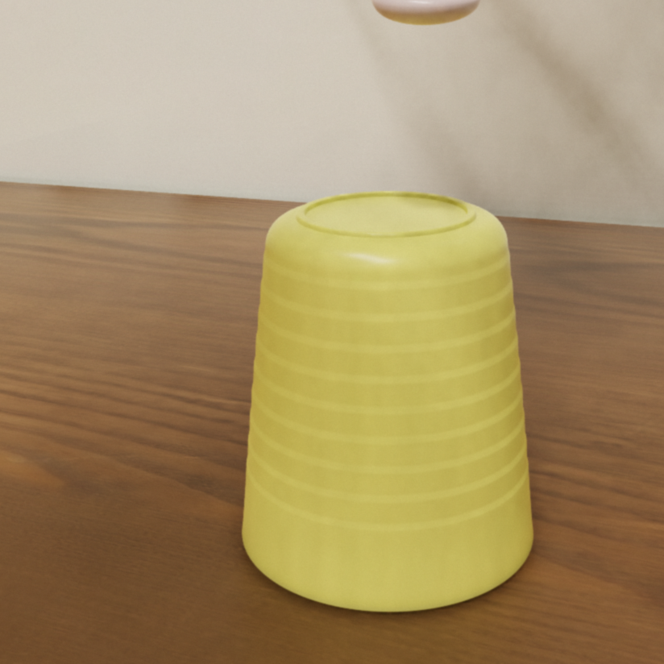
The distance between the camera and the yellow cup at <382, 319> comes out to 213 mm.
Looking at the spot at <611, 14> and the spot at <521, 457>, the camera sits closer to the spot at <521, 457>.
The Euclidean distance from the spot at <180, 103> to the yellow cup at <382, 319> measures 455 mm.
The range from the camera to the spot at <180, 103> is 632 mm.
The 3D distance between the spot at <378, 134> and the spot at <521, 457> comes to 379 mm.
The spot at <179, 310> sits 434 mm from the camera.
